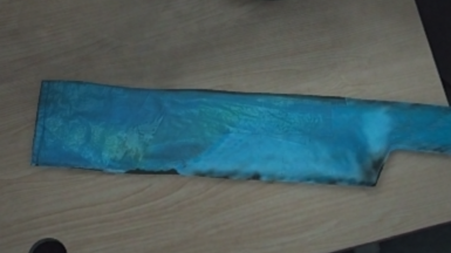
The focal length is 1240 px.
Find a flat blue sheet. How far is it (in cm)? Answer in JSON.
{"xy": [237, 117], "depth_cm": 162.4}
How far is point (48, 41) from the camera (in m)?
1.660
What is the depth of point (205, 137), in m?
1.613
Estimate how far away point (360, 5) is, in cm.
168.3
